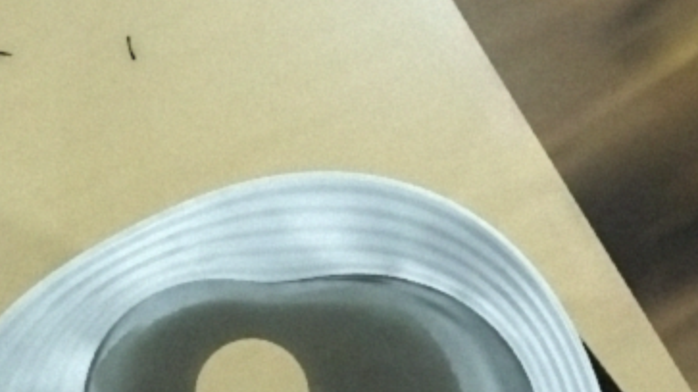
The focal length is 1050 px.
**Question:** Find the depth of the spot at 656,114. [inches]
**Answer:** It's 51.5in away.

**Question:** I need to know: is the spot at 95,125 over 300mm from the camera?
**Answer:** yes

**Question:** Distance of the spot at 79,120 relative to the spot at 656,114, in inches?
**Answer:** They're about 37.4in apart.

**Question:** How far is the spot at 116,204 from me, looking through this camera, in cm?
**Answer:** It's roughly 49.3cm from the lens.

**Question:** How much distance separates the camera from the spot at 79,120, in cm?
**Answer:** Looks like 49.9cm.

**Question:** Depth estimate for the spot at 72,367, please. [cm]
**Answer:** Looks like 9.8cm.

